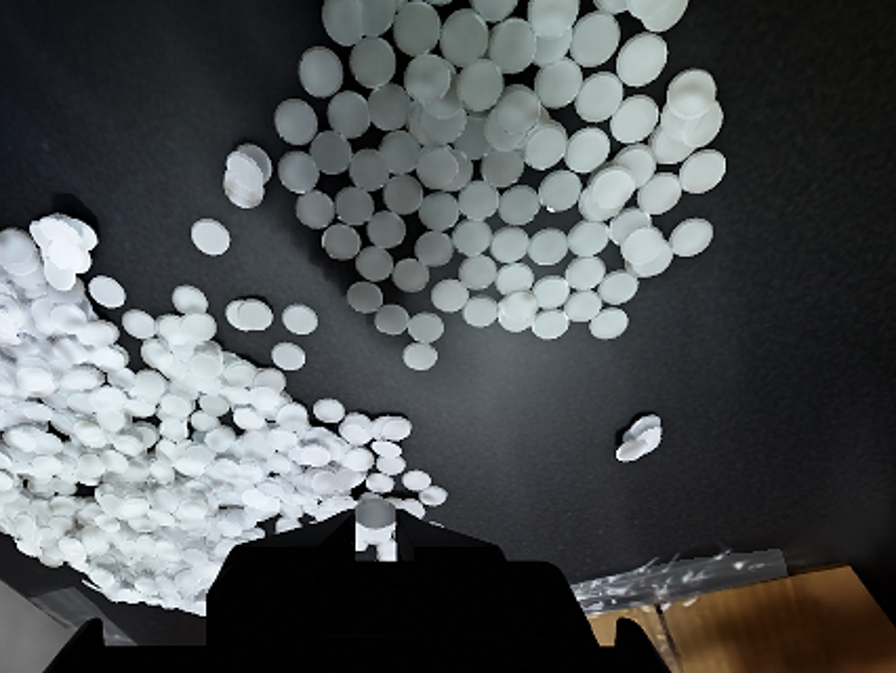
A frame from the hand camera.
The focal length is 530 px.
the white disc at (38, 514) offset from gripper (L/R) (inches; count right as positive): -8.0
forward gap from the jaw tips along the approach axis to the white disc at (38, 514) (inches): 4.7
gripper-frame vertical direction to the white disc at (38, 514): down
